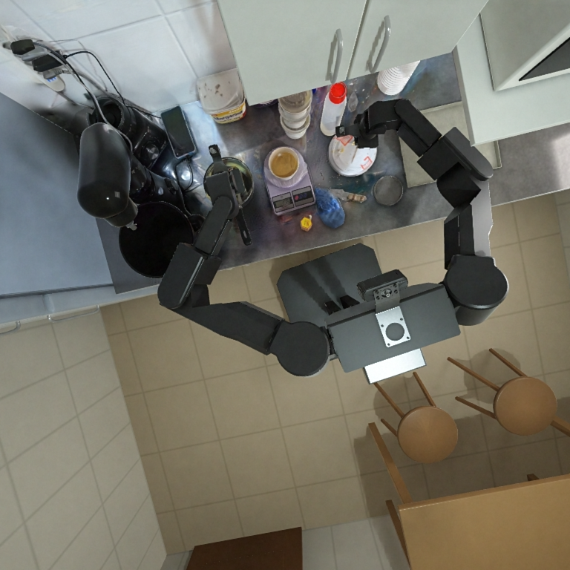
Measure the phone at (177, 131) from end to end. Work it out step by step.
Real span ≈ 19.3 cm
Edge pixels: (170, 109), (188, 161)
Span in pixels = √((188 - 170)² + (161 - 109)²) = 55 px
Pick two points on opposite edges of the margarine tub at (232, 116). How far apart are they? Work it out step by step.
Real span ≈ 11.4 cm
Edge pixels: (215, 120), (245, 109)
Span in pixels = √((245 - 215)² + (120 - 109)²) = 32 px
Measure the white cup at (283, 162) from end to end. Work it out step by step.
Real span ≈ 11.0 cm
Edge pixels: (283, 146), (283, 180)
Span in pixels = 180 - 146 = 34 px
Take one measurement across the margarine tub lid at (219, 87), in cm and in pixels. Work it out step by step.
Real span ≈ 12.1 cm
Edge pixels: (215, 73), (226, 110)
Span in pixels = √((226 - 215)² + (110 - 73)²) = 39 px
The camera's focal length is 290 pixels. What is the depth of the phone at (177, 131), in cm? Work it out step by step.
Depth = focal length × real span / span in pixels = 290 × 19.3 / 55 = 101.8 cm
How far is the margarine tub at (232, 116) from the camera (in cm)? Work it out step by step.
Depth = focal length × real span / span in pixels = 290 × 11.4 / 32 = 103.3 cm
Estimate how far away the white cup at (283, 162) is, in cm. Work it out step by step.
Depth = focal length × real span / span in pixels = 290 × 11.0 / 34 = 93.8 cm
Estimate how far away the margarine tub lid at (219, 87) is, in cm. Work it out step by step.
Depth = focal length × real span / span in pixels = 290 × 12.1 / 39 = 90.0 cm
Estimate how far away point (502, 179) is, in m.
1.052
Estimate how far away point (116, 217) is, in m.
0.721
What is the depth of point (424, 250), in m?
1.940
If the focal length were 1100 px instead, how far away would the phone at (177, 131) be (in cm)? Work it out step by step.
Depth = focal length × real span / span in pixels = 1100 × 19.3 / 55 = 386.0 cm
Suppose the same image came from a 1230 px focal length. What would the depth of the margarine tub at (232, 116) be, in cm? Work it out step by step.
Depth = focal length × real span / span in pixels = 1230 × 11.4 / 32 = 438.2 cm
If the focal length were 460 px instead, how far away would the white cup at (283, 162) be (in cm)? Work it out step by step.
Depth = focal length × real span / span in pixels = 460 × 11.0 / 34 = 148.8 cm
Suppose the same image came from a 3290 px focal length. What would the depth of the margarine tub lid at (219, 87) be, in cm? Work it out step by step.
Depth = focal length × real span / span in pixels = 3290 × 12.1 / 39 = 1020.7 cm
